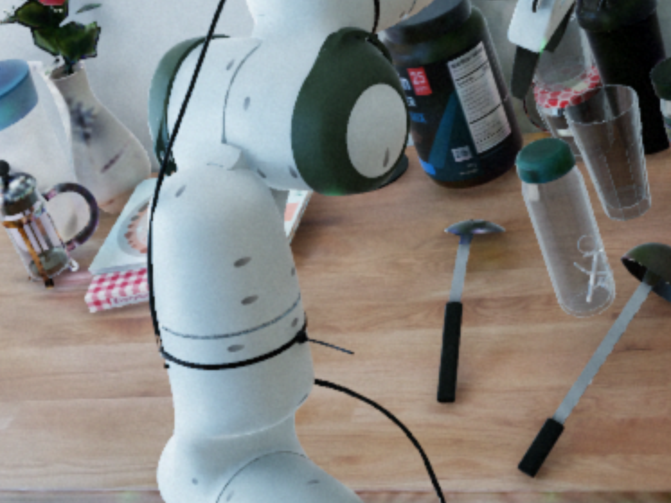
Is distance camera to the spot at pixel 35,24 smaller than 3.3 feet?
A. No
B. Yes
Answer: A
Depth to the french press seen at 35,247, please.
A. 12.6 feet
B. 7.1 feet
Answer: B
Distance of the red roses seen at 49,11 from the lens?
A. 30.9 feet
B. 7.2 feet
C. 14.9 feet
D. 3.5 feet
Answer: B
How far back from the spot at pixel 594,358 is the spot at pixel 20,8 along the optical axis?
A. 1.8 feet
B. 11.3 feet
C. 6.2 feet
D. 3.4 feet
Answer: A
